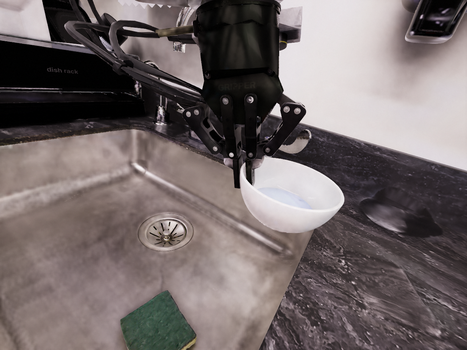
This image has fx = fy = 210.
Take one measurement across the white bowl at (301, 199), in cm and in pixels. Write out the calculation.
Physical span ≈ 10.0 cm
Edge pixels: (240, 181), (336, 213)
Span in the image = sqrt((336 - 240)^2 + (213 - 181)^2) = 101 px
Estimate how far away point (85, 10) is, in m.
0.784
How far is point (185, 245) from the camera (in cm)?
43.3
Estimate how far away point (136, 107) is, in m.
0.640
